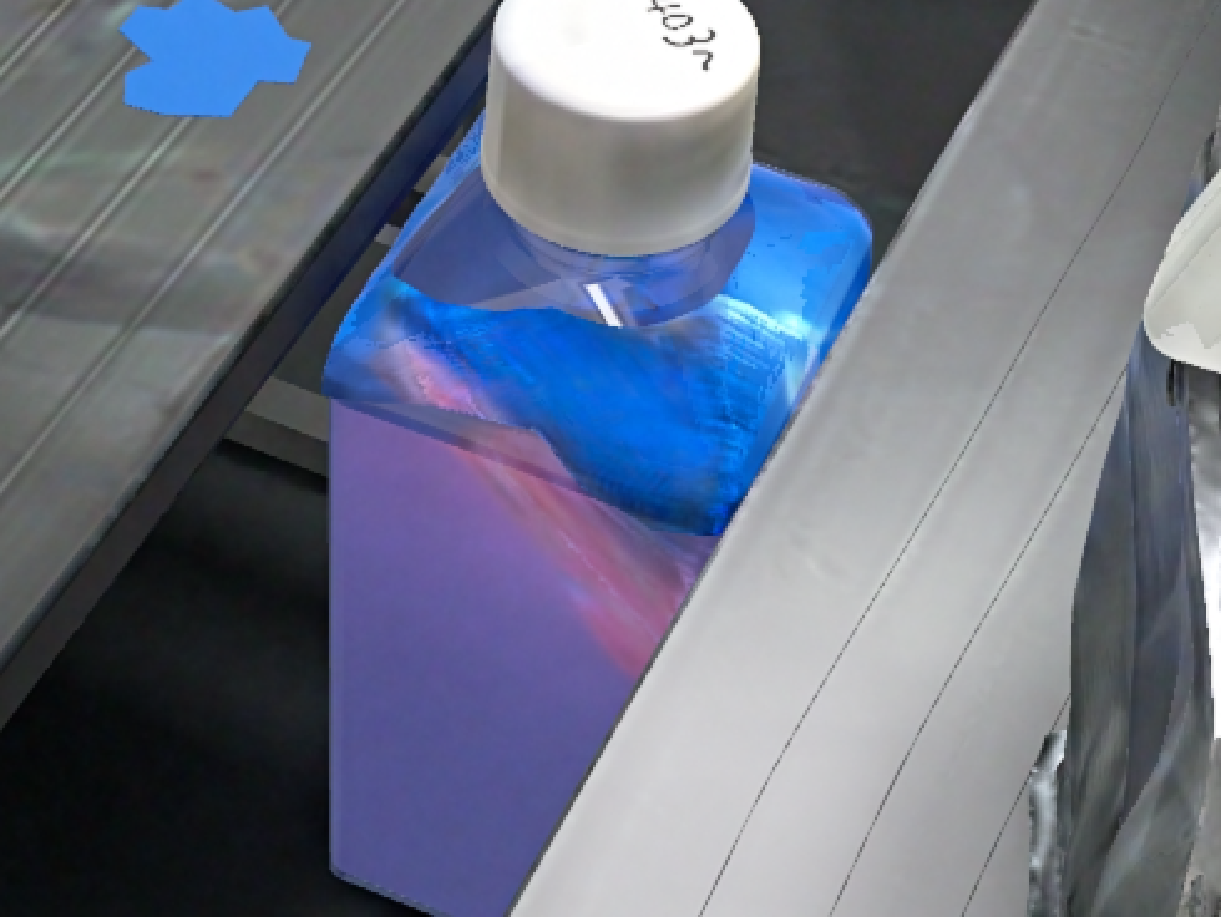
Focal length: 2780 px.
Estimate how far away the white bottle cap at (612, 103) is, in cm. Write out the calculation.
Real size ~ 3.8 cm
Edges: (488, 91), (754, 118)
Size in pixels = sqrt((754 - 488)**2 + (118 - 91)**2) = 267 px
Distance = focal length * real size / size in pixels = 2780 * 3.8 / 267 = 39.6 cm
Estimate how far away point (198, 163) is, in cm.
42.1
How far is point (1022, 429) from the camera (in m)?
0.395
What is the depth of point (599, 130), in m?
0.388
